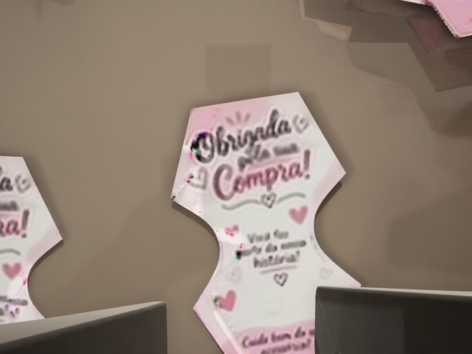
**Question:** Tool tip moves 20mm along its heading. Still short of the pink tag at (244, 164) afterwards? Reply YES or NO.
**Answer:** YES

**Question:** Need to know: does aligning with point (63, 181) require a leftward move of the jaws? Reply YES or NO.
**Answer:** YES

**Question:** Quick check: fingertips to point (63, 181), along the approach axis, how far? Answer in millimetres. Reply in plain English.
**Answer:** 38mm.

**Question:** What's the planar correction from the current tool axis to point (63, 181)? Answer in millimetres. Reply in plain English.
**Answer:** The gripper should go 52mm left and 25mm up.

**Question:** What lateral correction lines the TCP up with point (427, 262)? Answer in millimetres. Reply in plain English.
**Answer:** It's 57mm right.

